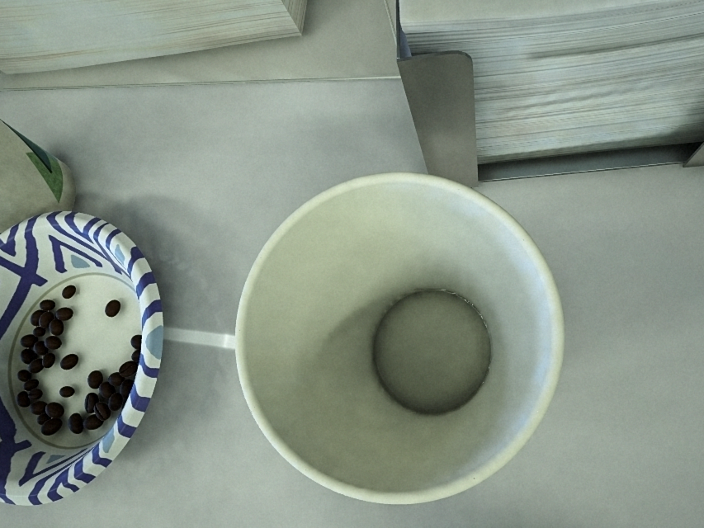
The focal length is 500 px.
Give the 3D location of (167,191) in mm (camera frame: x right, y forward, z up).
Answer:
(-112, 301, 44)

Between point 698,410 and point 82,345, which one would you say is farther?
point 82,345

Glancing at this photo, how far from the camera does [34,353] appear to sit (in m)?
0.294

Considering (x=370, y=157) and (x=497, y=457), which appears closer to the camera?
(x=497, y=457)

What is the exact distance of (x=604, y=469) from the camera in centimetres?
21.0

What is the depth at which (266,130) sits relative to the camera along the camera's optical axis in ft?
0.960

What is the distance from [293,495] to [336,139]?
0.187 meters

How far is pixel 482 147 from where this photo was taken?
0.758 feet

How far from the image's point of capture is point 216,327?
0.272 meters

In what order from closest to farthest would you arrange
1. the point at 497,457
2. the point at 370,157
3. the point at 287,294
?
the point at 497,457 → the point at 287,294 → the point at 370,157

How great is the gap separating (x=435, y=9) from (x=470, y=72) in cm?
2.3

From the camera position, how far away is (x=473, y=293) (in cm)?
20.8

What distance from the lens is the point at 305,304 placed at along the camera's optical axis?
17.5cm

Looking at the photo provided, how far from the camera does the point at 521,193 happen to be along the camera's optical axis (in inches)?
9.65

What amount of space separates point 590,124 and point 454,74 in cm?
8.7

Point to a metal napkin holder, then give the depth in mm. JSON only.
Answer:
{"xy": [442, 94], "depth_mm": 170}

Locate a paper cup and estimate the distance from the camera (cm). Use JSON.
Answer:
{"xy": [431, 384], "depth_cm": 22.8}

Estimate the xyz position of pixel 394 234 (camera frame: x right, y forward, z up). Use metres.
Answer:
(0.015, 0.176, 0.010)

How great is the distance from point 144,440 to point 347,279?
0.161 meters
